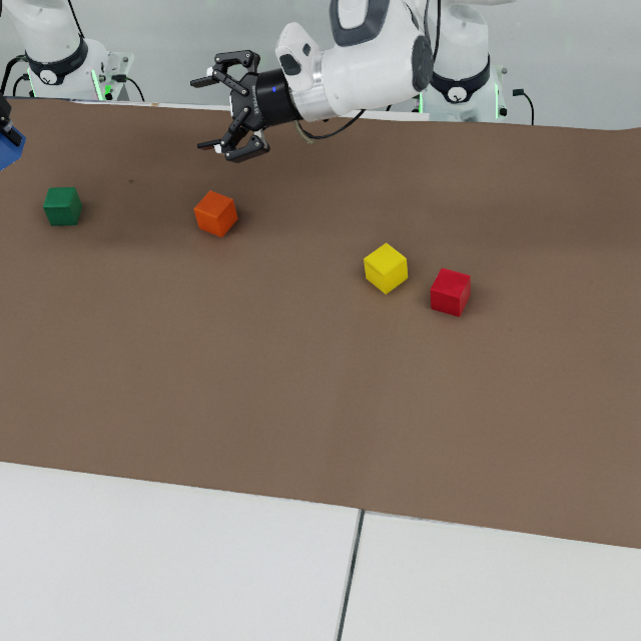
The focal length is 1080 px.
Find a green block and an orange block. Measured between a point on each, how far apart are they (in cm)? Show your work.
Green block: pixel (65, 208), depth ≈ 187.0 cm
Orange block: pixel (212, 215), depth ≈ 180.9 cm
Difference across the image ≈ 26.2 cm
Depth difference = 187.0 - 180.9 = 6.1 cm
Distance = √(difference across the image² + depth difference²) = √(26.2² + 6.1²) = 26.9 cm
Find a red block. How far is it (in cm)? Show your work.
Location: (457, 285)
Edges: (444, 312), (456, 271)
Span in pixels = √((456 - 444)² + (312 - 271)²) = 43 px
Physical span ≈ 6.6 cm
Depth = focal length × physical span / span in pixels = 1080 × 6.6 / 43 = 165.8 cm
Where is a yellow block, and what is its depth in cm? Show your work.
Location: (390, 266)
Edges: (373, 251), (398, 285)
Span in pixels = √((398 - 373)² + (285 - 251)²) = 42 px
Physical span ≈ 6.7 cm
Depth = focal length × physical span / span in pixels = 1080 × 6.7 / 42 = 172.3 cm
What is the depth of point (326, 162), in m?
1.927
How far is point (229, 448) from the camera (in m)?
1.572
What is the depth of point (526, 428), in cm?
153.7
